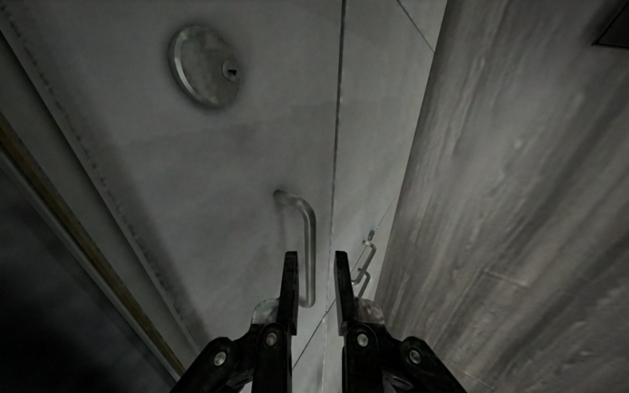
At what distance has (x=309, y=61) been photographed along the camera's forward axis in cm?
12.2

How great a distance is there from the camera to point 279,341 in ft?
0.252

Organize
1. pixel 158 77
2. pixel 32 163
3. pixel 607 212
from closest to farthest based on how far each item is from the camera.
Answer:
pixel 158 77 → pixel 32 163 → pixel 607 212

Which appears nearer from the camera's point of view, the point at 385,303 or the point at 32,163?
the point at 32,163

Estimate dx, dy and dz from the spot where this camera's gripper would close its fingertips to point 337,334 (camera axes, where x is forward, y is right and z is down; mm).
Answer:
(318, 51, 272)

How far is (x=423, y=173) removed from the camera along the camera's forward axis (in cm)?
76.4

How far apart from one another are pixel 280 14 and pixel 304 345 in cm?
33.7

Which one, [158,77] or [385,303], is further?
[385,303]

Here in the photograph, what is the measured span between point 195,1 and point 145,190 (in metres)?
0.067

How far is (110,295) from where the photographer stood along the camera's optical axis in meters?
0.062

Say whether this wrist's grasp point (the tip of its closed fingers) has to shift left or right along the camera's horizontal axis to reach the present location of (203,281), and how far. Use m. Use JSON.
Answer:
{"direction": "left", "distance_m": 0.058}

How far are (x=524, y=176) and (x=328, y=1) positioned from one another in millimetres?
811

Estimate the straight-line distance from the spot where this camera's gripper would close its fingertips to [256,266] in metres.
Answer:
0.043

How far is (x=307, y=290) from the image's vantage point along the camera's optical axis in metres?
0.151

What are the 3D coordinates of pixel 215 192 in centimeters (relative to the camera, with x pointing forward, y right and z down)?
(9.2, -4.6, -0.2)

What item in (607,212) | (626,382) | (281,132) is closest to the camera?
(281,132)

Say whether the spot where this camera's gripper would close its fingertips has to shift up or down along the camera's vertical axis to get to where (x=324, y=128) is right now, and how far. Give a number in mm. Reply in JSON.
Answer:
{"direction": "up", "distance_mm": 94}

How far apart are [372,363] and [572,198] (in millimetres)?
892

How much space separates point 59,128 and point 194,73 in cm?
4.6

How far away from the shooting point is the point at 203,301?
10.3cm

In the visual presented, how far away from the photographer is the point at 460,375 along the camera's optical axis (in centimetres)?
107.7

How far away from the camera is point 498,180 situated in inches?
25.49

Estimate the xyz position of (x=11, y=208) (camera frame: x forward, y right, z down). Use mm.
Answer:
(41, -64, 3)

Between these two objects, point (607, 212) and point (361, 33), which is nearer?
point (361, 33)

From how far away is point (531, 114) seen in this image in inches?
21.61

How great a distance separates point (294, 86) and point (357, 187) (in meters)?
0.180

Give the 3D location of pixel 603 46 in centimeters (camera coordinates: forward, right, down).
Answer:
(41.1, 60.7, -31.6)
